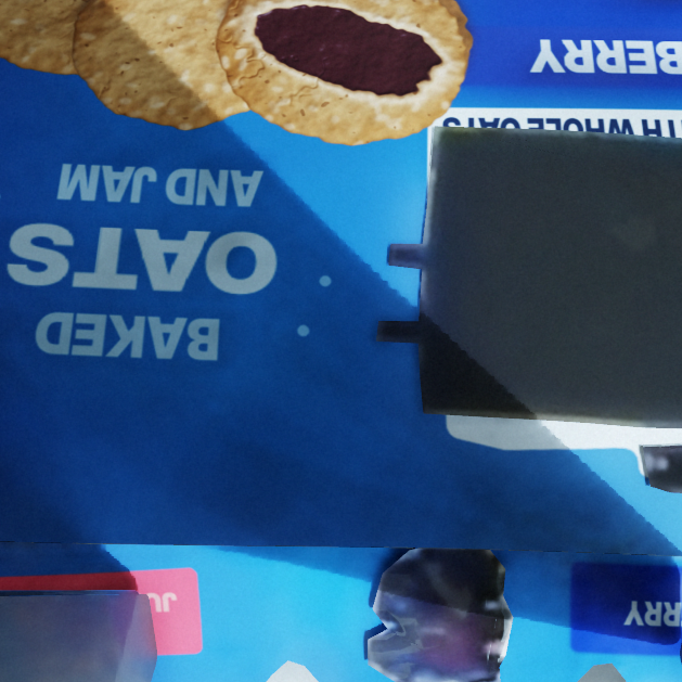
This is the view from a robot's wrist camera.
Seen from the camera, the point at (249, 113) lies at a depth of 137mm.
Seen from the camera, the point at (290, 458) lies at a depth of 116mm.
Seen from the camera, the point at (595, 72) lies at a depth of 137mm.
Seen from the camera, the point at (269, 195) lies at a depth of 131mm.
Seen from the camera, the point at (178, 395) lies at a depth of 120mm.
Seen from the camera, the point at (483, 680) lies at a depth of 118mm.
